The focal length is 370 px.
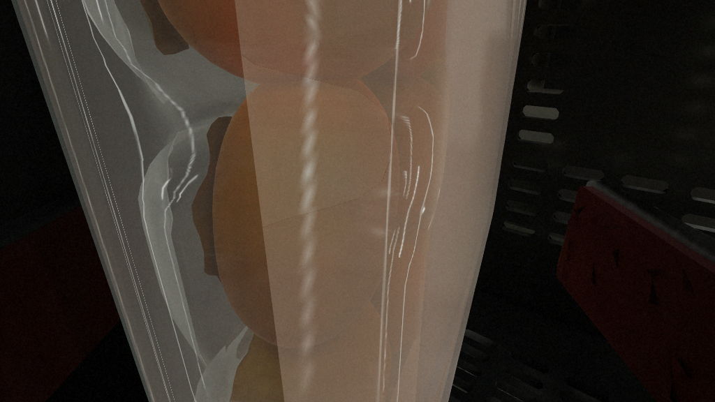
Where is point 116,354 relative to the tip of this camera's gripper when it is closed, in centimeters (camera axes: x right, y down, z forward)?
(-7.1, 3.9, 2.9)

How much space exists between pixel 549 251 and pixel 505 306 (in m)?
0.059

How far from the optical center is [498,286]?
0.309m

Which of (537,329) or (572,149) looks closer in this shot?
(572,149)

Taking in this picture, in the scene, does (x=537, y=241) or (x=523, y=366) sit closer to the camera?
(x=523, y=366)

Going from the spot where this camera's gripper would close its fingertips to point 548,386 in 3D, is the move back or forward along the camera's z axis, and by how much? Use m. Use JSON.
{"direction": "forward", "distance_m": 0.152}

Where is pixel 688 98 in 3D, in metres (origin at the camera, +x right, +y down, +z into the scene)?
(0.191, -0.059, 0.211)

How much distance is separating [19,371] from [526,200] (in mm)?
289

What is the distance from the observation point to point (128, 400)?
0.113 metres

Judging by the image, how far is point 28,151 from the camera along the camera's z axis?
0.267 ft

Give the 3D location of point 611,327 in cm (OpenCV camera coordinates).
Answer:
(4.2, 2.1, 6.1)

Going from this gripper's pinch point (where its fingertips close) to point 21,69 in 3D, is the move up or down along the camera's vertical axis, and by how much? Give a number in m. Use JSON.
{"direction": "up", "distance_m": 0.033}

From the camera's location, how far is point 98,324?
6.0cm

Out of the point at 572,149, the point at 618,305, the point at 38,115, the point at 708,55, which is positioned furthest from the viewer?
the point at 572,149

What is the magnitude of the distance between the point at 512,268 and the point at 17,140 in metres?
0.304

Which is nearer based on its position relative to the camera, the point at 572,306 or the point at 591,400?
the point at 591,400

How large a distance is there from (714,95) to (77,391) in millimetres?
316

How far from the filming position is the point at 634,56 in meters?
0.220

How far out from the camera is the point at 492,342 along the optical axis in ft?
0.869

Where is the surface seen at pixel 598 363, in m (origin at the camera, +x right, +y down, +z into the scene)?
(0.164, 0.111, 0.249)

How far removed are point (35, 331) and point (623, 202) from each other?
3.58 inches

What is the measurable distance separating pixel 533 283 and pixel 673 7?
0.198m

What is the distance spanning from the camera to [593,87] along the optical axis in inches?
9.27

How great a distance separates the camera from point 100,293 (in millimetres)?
60

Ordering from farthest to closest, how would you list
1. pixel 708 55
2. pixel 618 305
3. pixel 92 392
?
pixel 708 55
pixel 92 392
pixel 618 305

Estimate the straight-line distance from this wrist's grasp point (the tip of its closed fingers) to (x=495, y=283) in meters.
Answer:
0.268

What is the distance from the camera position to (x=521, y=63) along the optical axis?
0.839 ft
